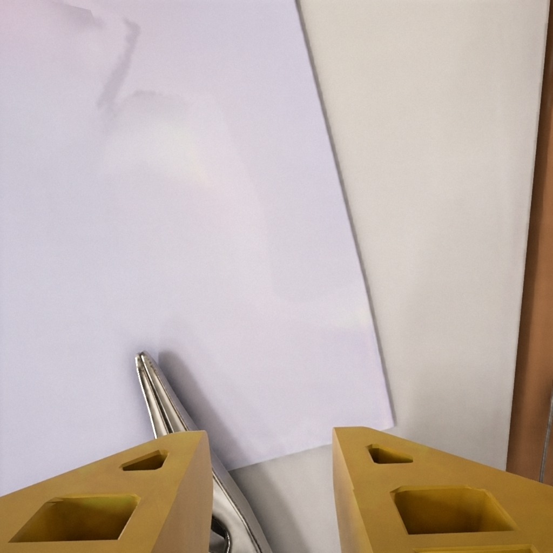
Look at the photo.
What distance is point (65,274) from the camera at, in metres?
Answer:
0.140 m
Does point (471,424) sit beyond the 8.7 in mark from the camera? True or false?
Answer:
False
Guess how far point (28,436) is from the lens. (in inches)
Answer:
5.8 in
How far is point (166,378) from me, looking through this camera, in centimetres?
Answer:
14.5 cm
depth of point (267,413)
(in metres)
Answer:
0.147 m
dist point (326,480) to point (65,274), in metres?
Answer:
0.078 m
